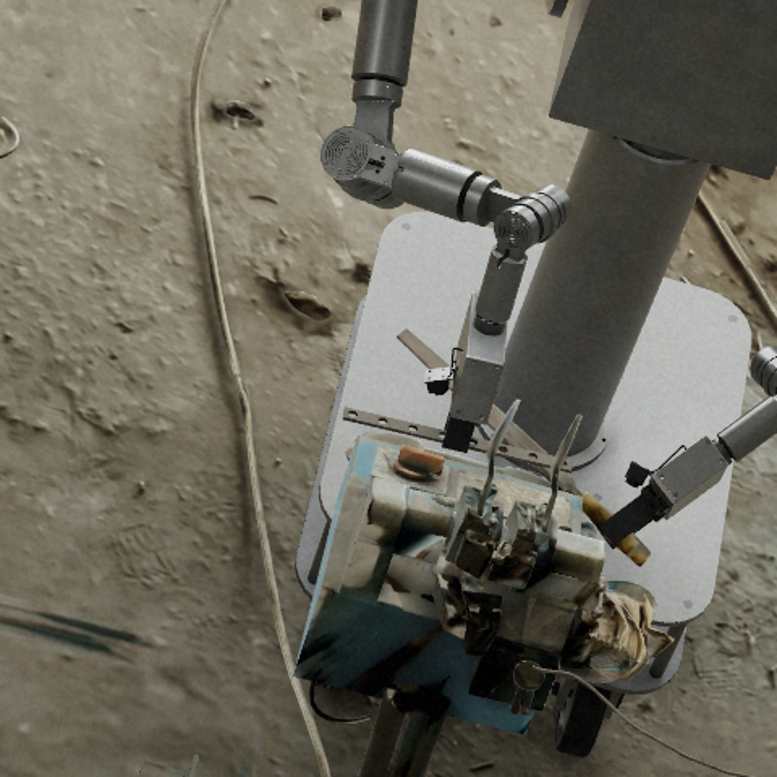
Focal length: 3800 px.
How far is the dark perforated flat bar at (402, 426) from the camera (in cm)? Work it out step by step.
True size: about 11.4 cm
Endpoints: (343, 413), (438, 435)
Size in the image = sqrt((438 - 343)^2 + (435 - 413)^2) = 98 px
Depth = focal length * true size / size in the image = 3800 * 11.4 / 98 = 442.0 cm
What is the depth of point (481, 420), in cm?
432.5
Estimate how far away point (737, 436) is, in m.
4.564
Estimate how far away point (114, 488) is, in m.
5.392
